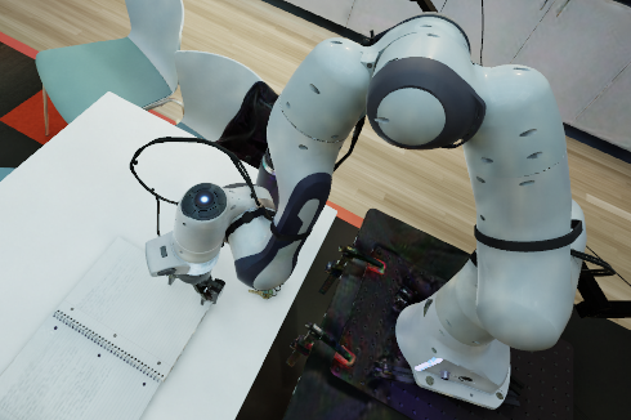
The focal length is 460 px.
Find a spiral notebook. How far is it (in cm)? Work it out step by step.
Position in the image: (77, 397)
Edges: (44, 322), (150, 398)
Span in pixels = √((150 - 44)² + (398 - 322)²) = 130 px
Real span ≈ 26.5 cm
Depth = focal length · real span / span in pixels = 460 · 26.5 / 130 = 93.8 cm
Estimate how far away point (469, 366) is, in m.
0.790
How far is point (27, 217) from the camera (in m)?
1.077
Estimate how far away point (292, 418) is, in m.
0.813
